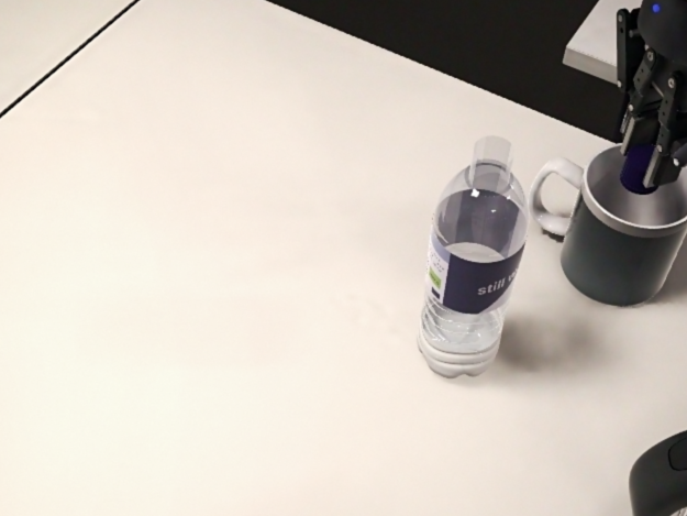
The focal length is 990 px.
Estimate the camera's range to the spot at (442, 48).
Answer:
around 2.10 m
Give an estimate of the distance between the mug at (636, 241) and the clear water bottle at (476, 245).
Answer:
around 0.18 m
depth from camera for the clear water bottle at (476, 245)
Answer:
around 0.62 m
